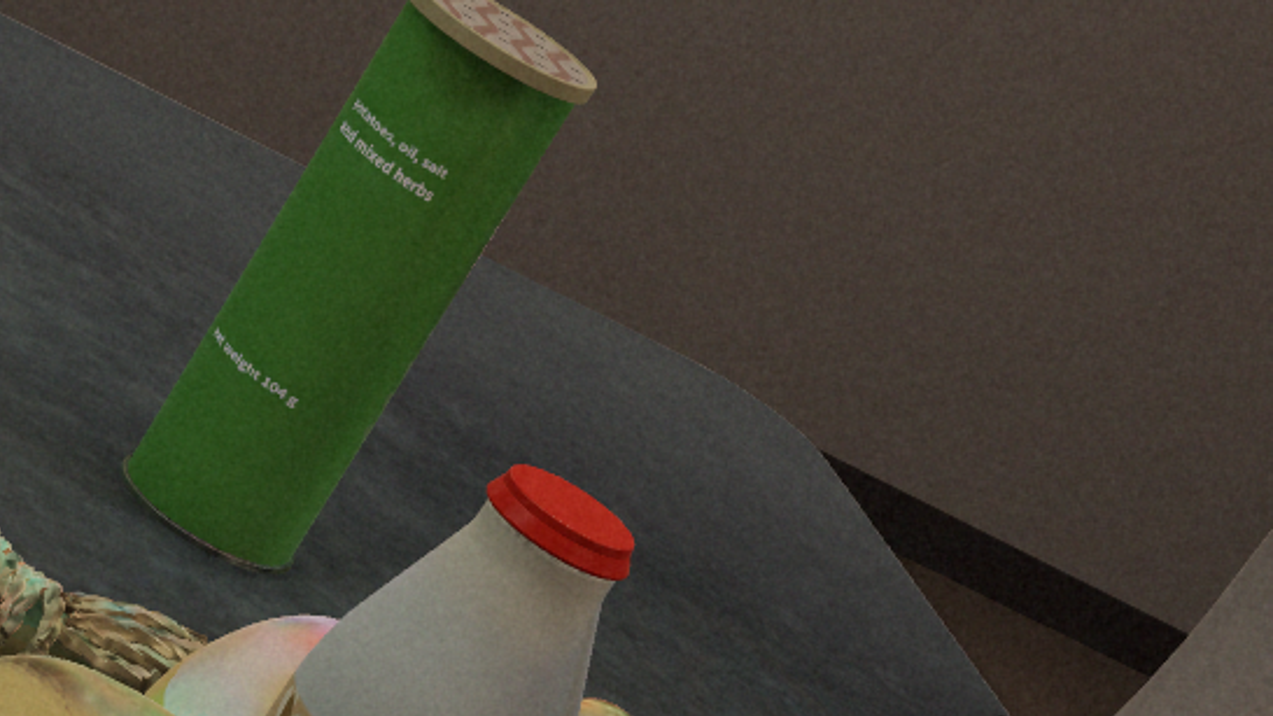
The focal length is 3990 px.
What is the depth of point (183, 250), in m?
1.614
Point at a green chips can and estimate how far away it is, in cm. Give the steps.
Position in the image: (292, 439)
Edge pixels: (189, 543), (486, 61)
Size in pixels = √((486 − 189)² + (543 − 61)²) = 566 px
Physical size ≈ 18.7 cm
Distance = focal length × physical size ÷ size in pixels = 3990 × 18.7 ÷ 566 = 131.8 cm
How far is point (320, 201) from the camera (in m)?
1.289
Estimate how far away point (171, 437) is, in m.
1.320
